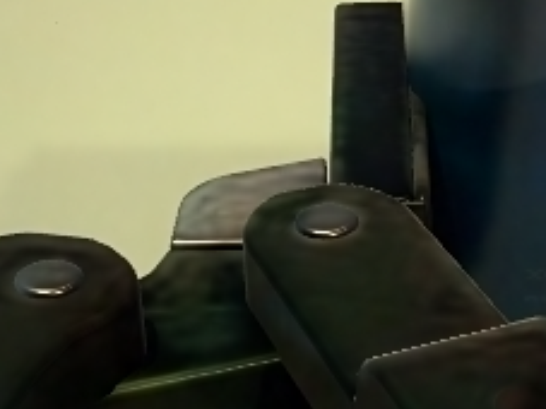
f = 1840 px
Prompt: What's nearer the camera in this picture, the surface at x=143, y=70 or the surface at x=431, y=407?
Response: The surface at x=431, y=407

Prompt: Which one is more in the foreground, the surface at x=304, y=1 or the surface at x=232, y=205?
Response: The surface at x=232, y=205

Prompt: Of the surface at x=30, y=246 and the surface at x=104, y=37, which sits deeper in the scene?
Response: The surface at x=104, y=37

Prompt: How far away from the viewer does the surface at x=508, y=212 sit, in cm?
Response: 14.5 cm

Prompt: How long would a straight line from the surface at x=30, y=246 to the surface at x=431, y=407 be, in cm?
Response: 3.6 cm

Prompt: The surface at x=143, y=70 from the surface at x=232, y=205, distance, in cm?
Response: 16.3 cm

